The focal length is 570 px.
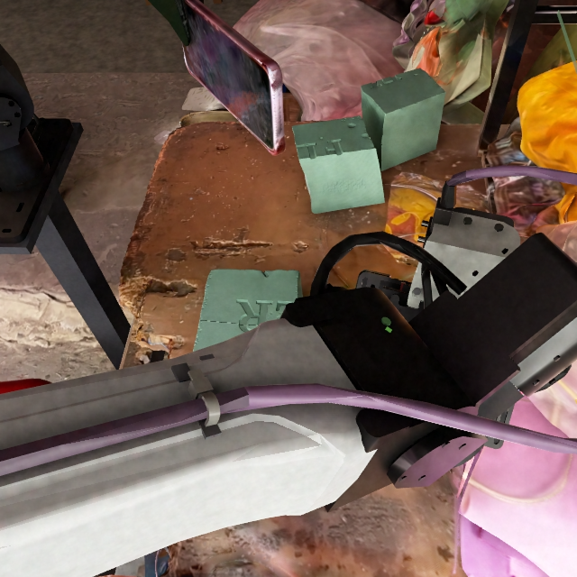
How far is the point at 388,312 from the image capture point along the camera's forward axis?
242 mm

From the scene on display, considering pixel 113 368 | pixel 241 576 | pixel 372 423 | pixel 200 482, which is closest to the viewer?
pixel 200 482

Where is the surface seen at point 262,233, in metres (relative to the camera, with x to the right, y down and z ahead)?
(-0.027, -0.058, 0.608)

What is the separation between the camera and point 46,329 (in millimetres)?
1379

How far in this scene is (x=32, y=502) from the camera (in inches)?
5.55

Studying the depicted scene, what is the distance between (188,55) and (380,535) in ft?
1.518

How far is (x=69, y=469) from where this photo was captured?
148mm

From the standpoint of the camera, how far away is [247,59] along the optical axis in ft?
1.470

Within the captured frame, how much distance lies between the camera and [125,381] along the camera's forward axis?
0.175 m

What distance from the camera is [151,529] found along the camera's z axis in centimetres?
16.7

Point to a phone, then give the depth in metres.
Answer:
[231,54], 0.469 metres

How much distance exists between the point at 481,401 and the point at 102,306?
0.714 m

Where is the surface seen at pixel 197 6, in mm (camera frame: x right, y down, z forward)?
(-78, -242, 489)

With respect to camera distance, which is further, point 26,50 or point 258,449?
point 26,50

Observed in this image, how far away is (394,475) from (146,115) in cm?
166.4

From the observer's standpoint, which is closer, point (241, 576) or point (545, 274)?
point (545, 274)

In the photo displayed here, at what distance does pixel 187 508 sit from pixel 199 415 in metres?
0.029

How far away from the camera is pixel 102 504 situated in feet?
0.485
